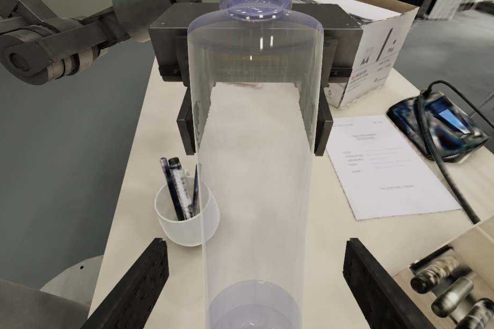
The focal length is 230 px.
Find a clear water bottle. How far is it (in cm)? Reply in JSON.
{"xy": [248, 57], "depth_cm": 8.1}
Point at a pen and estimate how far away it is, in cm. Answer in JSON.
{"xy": [180, 181], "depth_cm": 34.6}
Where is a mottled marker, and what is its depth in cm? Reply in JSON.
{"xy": [427, 279], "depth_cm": 28.1}
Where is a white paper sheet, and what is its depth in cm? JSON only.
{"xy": [354, 154], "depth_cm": 53.3}
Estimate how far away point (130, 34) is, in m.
0.361
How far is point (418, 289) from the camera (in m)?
0.279
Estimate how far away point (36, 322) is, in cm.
45.0
